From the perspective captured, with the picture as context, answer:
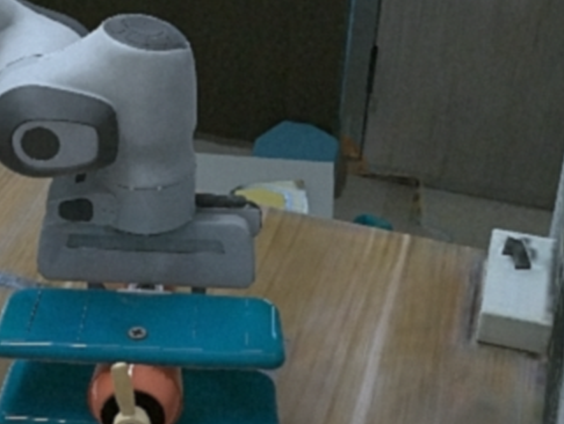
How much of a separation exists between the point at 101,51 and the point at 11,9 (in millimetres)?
131

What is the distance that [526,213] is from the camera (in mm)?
2791

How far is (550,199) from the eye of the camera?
283.7 centimetres

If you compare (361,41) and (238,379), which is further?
(361,41)

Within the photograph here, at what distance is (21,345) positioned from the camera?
0.943m

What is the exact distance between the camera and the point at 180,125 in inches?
37.46

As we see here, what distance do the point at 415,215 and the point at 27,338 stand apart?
1892 mm

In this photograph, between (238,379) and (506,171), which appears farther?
(506,171)

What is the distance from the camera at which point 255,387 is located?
1.048 metres

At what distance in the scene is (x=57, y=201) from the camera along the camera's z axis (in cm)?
98.9

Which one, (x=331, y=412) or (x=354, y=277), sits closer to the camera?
(x=331, y=412)

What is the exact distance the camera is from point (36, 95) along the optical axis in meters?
0.910

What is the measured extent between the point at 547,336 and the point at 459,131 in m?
1.618

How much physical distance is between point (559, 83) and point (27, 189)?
1.592 metres

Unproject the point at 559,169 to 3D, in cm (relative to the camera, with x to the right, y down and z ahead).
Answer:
(66.0, -10.2, 280.4)

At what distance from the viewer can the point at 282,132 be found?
2.785 m

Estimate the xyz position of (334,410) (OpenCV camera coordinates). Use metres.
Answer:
(0.052, 0.198, 1.165)
